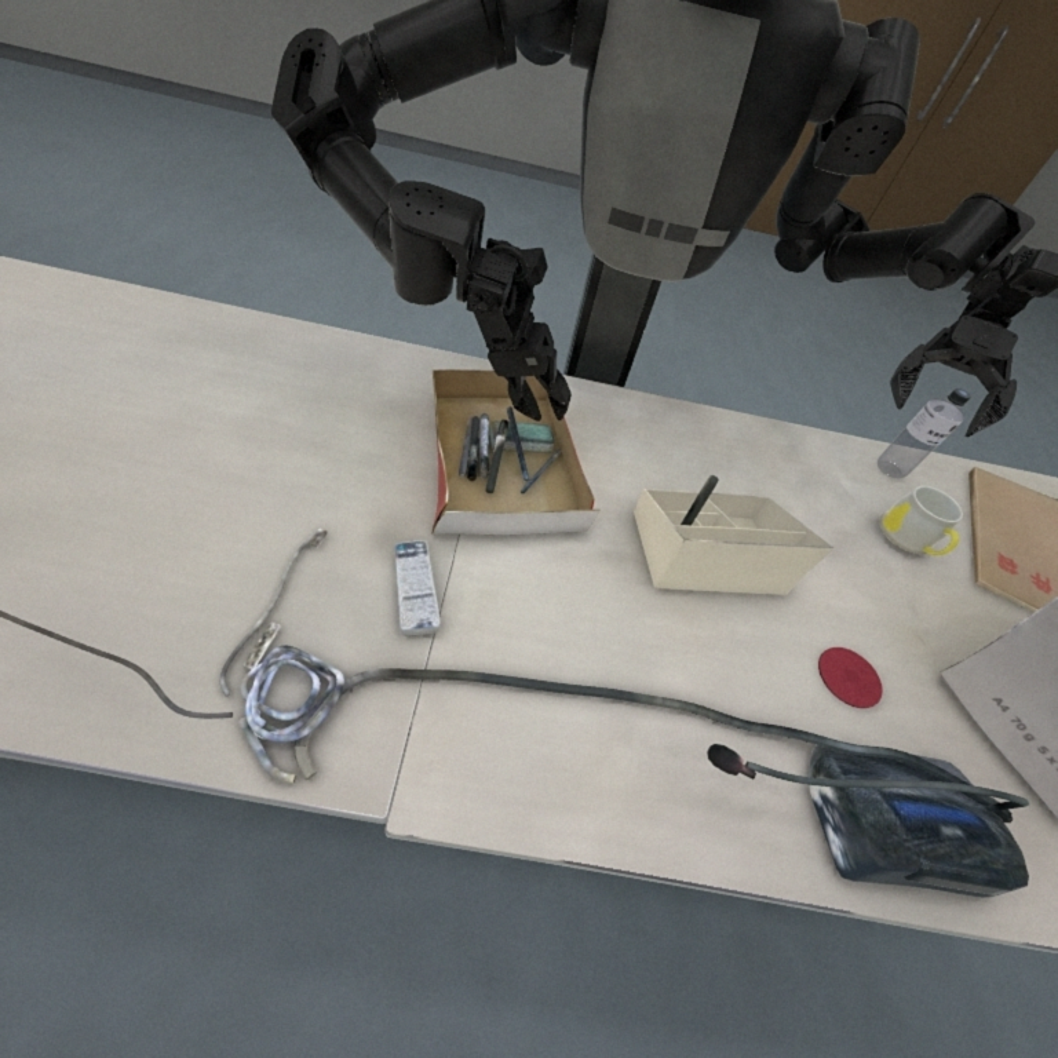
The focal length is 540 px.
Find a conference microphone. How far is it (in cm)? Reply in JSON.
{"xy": [959, 852], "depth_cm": 57.3}
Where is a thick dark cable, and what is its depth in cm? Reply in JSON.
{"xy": [407, 674], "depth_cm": 65.8}
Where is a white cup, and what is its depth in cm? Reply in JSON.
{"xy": [937, 509], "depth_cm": 95.6}
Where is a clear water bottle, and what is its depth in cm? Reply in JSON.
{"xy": [937, 419], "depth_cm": 97.7}
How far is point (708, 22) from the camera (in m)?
0.62
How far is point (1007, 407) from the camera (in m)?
0.76
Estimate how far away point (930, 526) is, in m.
0.90
